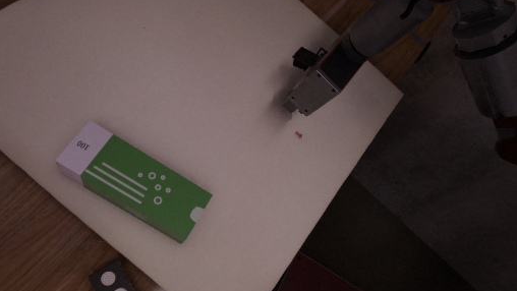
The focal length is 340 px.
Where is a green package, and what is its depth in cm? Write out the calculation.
Position in the image: (124, 180)
Opposite edges: (70, 143), (197, 219)
Apparent size = sqrt((197 - 70)^2 + (219 - 143)^2) = 148 px
Actual size: about 20.2 cm
Depth = focal length * actual size / apparent size = 340 * 20.2 / 148 = 46.4 cm
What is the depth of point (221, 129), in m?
0.594
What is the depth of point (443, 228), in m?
1.569
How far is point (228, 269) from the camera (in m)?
0.529
